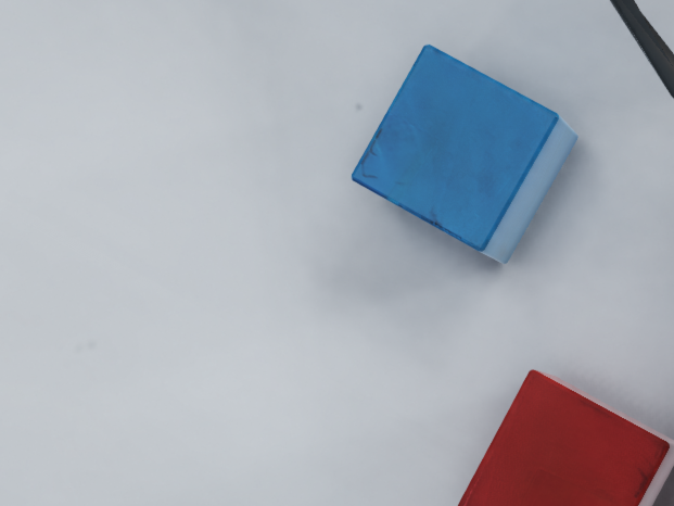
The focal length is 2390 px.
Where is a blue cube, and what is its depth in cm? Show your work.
Pixel: (466, 182)
Edges: (427, 222), (504, 85)
Size in the image = sqrt((504 - 427)**2 + (222 - 85)**2) = 157 px
True size ~ 4.9 cm
Depth = focal length * true size / size in the image = 2390 * 4.9 / 157 = 74.6 cm
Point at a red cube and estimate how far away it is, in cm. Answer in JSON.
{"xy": [552, 466], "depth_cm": 73.5}
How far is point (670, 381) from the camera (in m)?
0.778
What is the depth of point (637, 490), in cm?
72.8
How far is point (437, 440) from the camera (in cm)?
79.4
